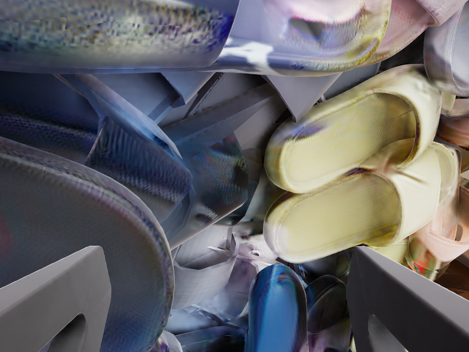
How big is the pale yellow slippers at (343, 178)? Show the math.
Physical size ~ 19.6 cm
Edge pixels: (264, 217), (435, 135)
Apparent size = sqrt((435 - 264)**2 + (217 - 135)**2) = 190 px
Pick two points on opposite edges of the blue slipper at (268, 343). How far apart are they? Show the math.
Physical size ~ 7.4 cm
Edge pixels: (245, 343), (308, 343)
Apparent size = 308 - 245 = 63 px
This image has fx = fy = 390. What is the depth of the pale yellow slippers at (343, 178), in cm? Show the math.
Depth = focal length * physical size / apparent size = 390 * 19.6 / 190 = 40.2 cm
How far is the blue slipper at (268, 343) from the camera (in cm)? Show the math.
Depth = focal length * physical size / apparent size = 390 * 7.4 / 63 = 45.8 cm
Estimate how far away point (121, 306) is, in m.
0.145
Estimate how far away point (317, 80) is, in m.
0.334
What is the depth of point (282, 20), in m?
0.187
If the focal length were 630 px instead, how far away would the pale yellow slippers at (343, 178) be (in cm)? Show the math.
Depth = focal length * physical size / apparent size = 630 * 19.6 / 190 = 65.0 cm
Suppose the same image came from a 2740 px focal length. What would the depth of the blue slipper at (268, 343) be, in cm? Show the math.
Depth = focal length * physical size / apparent size = 2740 * 7.4 / 63 = 321.8 cm
